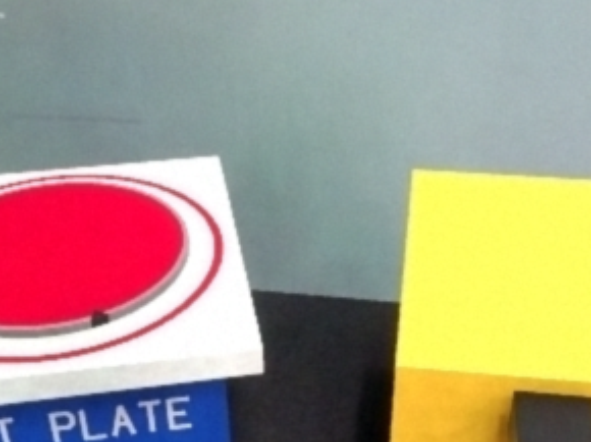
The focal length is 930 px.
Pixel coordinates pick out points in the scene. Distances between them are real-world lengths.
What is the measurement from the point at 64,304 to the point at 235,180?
49.6 cm

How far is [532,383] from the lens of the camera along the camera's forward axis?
27.3 centimetres

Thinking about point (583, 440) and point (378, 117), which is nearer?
point (583, 440)

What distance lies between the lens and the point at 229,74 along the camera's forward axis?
78.0cm

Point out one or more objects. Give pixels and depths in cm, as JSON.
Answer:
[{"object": "yellow box", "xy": [514, 440], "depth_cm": 26.3}]

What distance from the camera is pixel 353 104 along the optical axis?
77.7 cm

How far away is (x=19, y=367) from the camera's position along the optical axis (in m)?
0.32

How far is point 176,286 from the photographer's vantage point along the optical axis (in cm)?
35.9

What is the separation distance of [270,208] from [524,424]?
1.942 feet

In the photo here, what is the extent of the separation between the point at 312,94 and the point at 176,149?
0.14 m

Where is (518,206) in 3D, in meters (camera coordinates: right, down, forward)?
(0.086, -0.005, 0.357)

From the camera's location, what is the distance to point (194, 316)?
342mm

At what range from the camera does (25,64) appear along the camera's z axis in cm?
80.5

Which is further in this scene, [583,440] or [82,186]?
[82,186]

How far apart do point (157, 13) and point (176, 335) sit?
0.48 m

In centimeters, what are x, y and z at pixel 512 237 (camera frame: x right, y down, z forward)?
(7.9, 0.6, 33.8)

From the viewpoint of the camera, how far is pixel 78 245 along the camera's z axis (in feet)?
1.24
